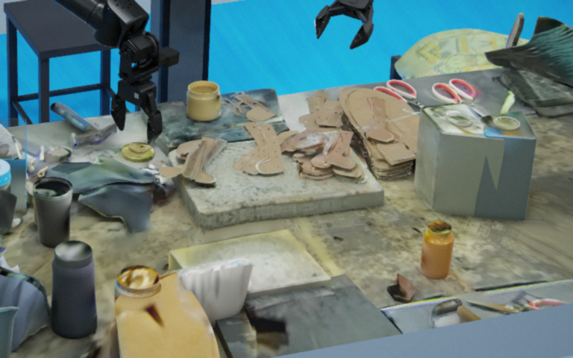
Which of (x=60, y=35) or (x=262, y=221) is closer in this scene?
(x=262, y=221)

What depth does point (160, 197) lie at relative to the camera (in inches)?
168.41

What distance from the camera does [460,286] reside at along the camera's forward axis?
13.185 ft

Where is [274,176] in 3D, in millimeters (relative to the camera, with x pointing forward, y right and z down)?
(4308, -30, -6)

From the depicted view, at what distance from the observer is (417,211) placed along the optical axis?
429.1cm

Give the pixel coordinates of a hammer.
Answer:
(64, 111)

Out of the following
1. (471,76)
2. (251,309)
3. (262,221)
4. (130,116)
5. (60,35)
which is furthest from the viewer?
(60,35)

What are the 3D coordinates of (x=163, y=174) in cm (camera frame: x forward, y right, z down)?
(426.3, -29.3, -1.0)

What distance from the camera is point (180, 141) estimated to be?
444.0 centimetres

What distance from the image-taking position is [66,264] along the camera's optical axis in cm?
367.3

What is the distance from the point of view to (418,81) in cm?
484.9

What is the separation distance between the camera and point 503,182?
4228mm

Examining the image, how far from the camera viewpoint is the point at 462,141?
13.719 ft

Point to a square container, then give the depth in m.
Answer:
[512, 171], 4.212 m

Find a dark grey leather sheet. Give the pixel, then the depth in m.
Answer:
(119, 188), 4.245 m

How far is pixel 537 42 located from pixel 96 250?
4.800ft

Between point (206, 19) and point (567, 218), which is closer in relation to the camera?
point (567, 218)

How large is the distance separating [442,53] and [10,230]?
1.778m

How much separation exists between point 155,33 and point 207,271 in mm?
1317

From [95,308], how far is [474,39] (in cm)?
201.2
